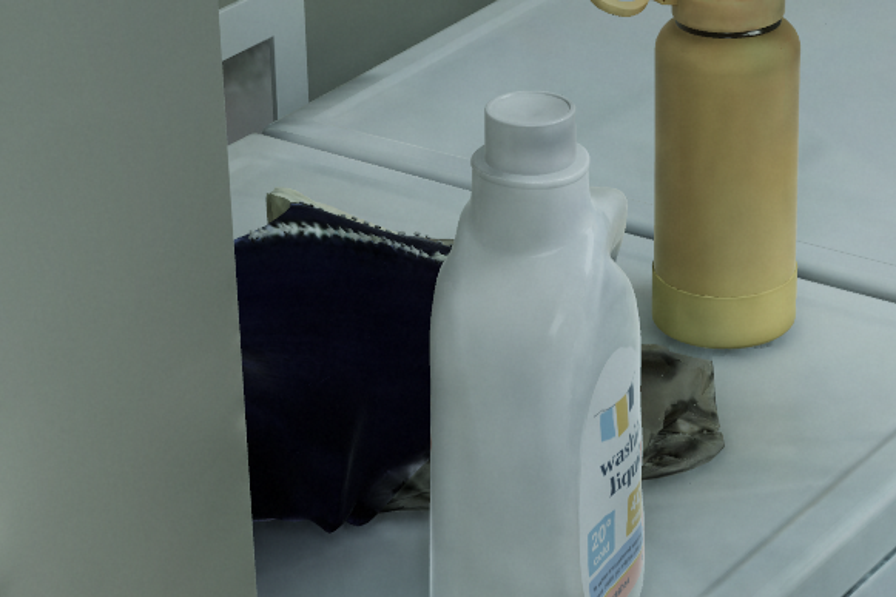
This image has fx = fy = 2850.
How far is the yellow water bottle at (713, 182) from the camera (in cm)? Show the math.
True size ≈ 9.0 cm
Endpoints: (654, 182), (797, 183)
Size in the image = √((797 - 654)² + (183 - 182)²) = 143 px
Depth = focal length · true size / size in the image = 2850 · 9.0 / 143 = 179.4 cm
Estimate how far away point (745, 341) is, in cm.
181.9
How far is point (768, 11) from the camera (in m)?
1.735
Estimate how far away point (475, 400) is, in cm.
141.9
